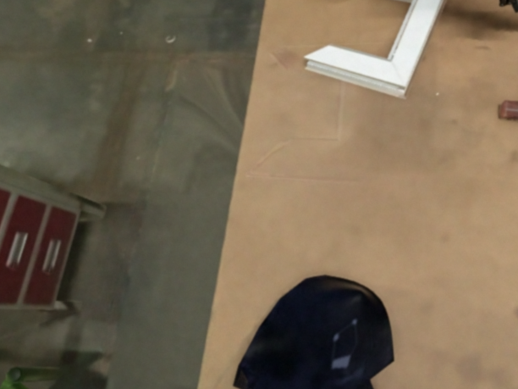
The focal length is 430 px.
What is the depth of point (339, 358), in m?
0.607
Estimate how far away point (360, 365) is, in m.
0.608
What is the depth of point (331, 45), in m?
0.798
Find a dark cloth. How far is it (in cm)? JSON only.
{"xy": [310, 330], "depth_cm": 62.2}
